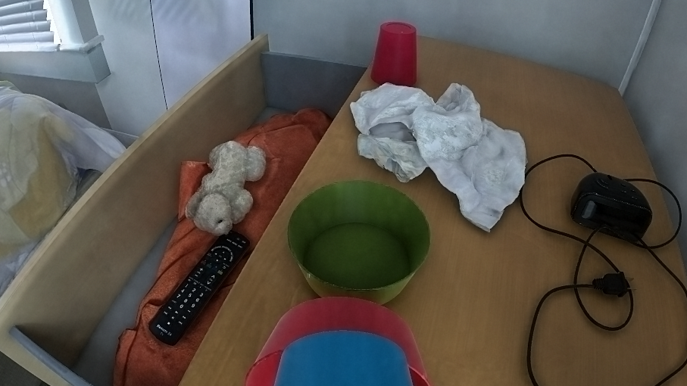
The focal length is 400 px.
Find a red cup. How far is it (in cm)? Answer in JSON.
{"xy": [385, 69], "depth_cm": 57.1}
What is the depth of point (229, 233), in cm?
62.4
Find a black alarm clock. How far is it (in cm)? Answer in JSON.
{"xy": [616, 194], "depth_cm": 38.1}
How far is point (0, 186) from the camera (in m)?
0.646
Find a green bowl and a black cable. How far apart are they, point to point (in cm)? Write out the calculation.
Green bowl: at (345, 259), depth ≈ 36.7 cm
Black cable: at (618, 284), depth ≈ 33.2 cm
Gap in the image plane ≈ 27.2 cm
Depth gap = 36.7 - 33.2 = 3.5 cm
Distance = √(gap in the image plane² + depth gap²) = √(27.2² + 3.5²) = 27.4 cm
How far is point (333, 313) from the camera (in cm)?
22.4
